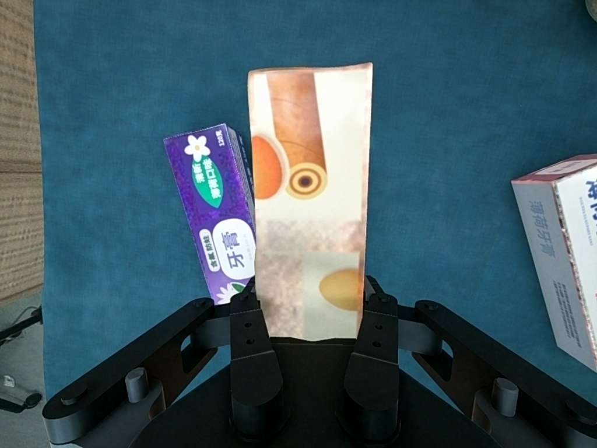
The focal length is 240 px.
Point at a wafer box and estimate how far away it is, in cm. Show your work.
Position in the image: (298, 166)
Endpoints: (254, 201), (367, 201)
Size in pixels = 367 - 254 = 113 px
Real size: about 5.1 cm
Depth = focal length * real size / size in pixels = 240 * 5.1 / 113 = 10.8 cm
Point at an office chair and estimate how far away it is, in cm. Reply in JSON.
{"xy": [33, 398], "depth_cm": 122.6}
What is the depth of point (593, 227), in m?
0.19
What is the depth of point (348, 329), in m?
0.12
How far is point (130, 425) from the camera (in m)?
0.06
